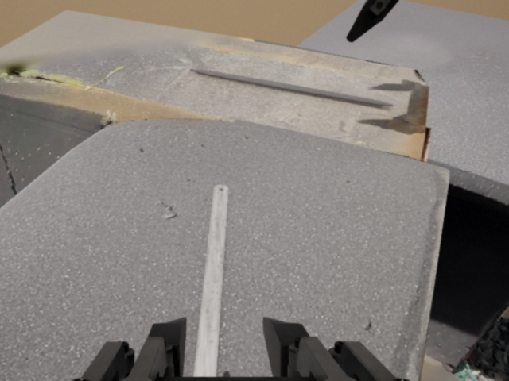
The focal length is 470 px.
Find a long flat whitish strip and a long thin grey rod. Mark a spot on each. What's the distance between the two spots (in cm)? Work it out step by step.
Long flat whitish strip: at (208, 337), depth ≈ 29.6 cm
Long thin grey rod: at (317, 91), depth ≈ 54.2 cm
Offset in the image plane ≈ 24.6 cm
Depth offset = 54.2 − 29.6 = 24.6 cm
Straight-line distance = √(offset in the image plane² + depth offset²) = √(24.6² + 24.6²) = 34.8 cm
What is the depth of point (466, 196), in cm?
81.7
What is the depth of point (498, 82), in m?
1.044
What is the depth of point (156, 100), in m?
0.545
